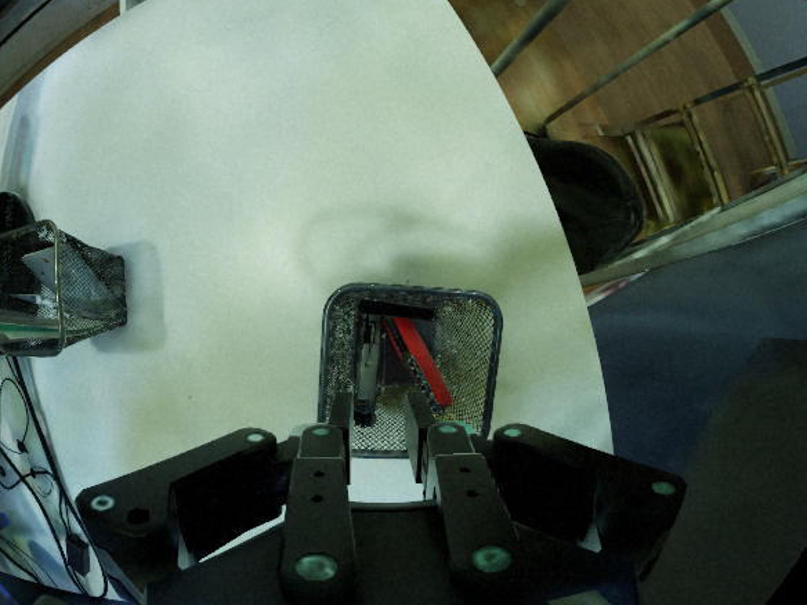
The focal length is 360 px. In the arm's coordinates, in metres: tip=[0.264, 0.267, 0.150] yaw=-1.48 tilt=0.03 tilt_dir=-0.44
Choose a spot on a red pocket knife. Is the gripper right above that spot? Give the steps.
Red pocket knife: pixel (412, 357)
Going straight down, the gripper lands at: (372, 373)
Error right in the picture ≈ 0.029 m
Error up in the picture ≈ 0.002 m
Picture right, in the arm's axes = (cos(yaw), sin(yaw)) = (cos(-1.48), sin(-1.48)) = (0.091, -0.996)
Picture up, in the arm's axes = (-sin(yaw), cos(yaw)) = (0.996, 0.091)
Move = error right * picture right + error up * picture up = 0.029 * (0.091, -0.996) + 0.002 * (0.996, 0.091) = (0.005, -0.029) m
New position = tip + move = (0.264, 0.267) + (0.005, -0.029) = (0.269, 0.238) m
Distance to move = sqrt(0.005^2 + (-0.029)^2) = 0.029 m
Lined up (within 0.02 m)? 0.029 >= 0.02, so no
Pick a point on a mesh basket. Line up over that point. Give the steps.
Mesh basket: pixel (326, 359)
Going straight down, the gripper lands at: (372, 373)
Error right in the picture ≈ -0.025 m
Error up in the picture ≈ 0.014 m
Picture right, in the arm's axes = (cos(yaw), sin(yaw)) = (cos(-1.48), sin(-1.48)) = (0.091, -0.996)
Picture up, in the arm's axes = (-sin(yaw), cos(yaw)) = (0.996, 0.091)
Move = error right * picture right + error up * picture up = -0.025 * (0.091, -0.996) + 0.014 * (0.996, 0.091) = (0.012, 0.026) m
New position = tip + move = (0.264, 0.267) + (0.012, 0.026) = (0.276, 0.293) m
Distance to move = sqrt(0.012^2 + 0.026^2) = 0.029 m
Already lined up (within 0.02 m)? 0.029 >= 0.02, so no
